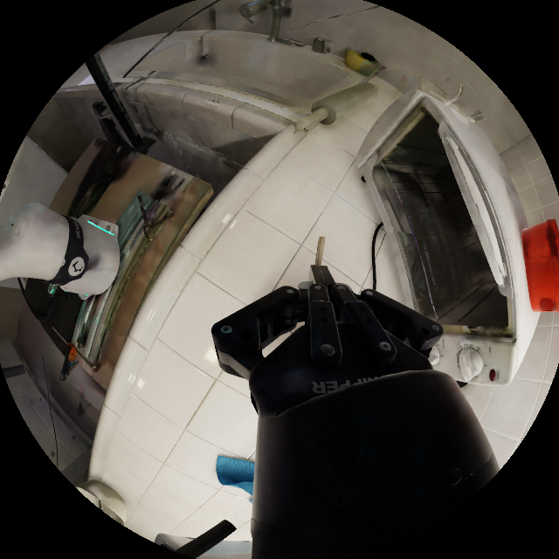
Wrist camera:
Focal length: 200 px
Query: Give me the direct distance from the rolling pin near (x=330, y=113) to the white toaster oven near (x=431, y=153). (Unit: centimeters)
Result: Around 23.4 centimeters.
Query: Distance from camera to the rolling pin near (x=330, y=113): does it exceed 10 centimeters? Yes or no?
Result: Yes
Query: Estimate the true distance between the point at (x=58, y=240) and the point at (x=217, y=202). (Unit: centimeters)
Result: Approximately 26.2 centimeters.
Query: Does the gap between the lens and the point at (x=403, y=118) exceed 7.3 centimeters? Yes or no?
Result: Yes
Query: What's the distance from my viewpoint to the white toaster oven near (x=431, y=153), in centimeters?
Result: It's about 14.8 centimeters away.
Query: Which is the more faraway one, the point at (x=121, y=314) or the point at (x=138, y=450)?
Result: It would be the point at (x=121, y=314).
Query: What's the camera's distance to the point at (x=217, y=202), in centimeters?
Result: I'd estimate 26.8 centimeters.
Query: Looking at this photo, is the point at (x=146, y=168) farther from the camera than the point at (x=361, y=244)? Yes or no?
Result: Yes
